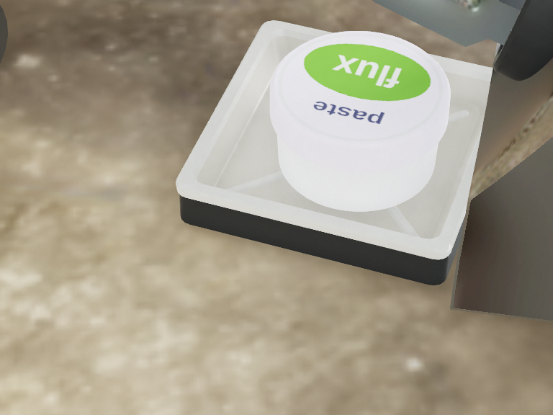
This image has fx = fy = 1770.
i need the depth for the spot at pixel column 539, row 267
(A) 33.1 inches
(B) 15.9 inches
B

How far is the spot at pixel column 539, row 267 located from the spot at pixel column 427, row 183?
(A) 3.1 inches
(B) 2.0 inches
B

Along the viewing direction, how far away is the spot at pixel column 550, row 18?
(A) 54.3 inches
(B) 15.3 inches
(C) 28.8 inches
B

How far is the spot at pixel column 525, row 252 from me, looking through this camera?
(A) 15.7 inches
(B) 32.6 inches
A

